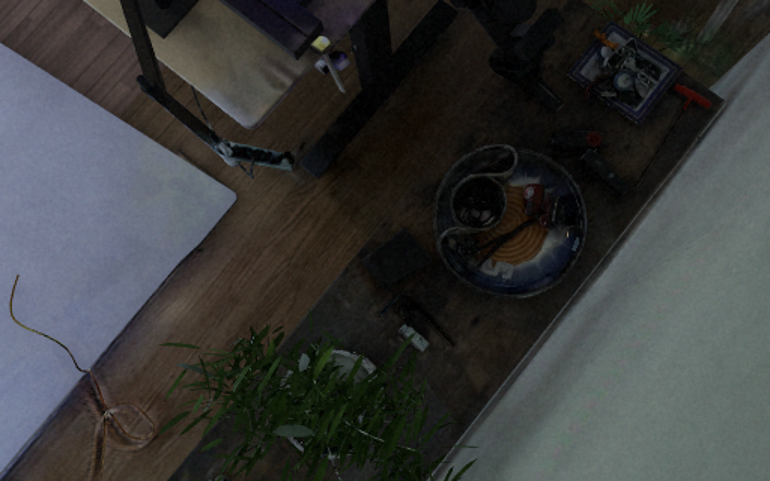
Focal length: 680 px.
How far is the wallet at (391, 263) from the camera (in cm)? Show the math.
Physical size ~ 10.3 cm
Opposite edges: (374, 277), (418, 243)
Size in the image = sqrt((418 - 374)**2 + (277 - 243)**2) = 56 px
Depth = focal length * physical size / size in the image = 680 * 10.3 / 56 = 125.1 cm
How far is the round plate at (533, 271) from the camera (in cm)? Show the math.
Physical size ~ 28.2 cm
Opposite edges: (433, 203), (584, 241)
Size in the image = sqrt((584 - 433)**2 + (241 - 203)**2) = 156 px
Depth = focal length * physical size / size in the image = 680 * 28.2 / 156 = 122.9 cm
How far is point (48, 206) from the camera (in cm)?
210.6
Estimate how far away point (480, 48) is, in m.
2.130
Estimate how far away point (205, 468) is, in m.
1.225
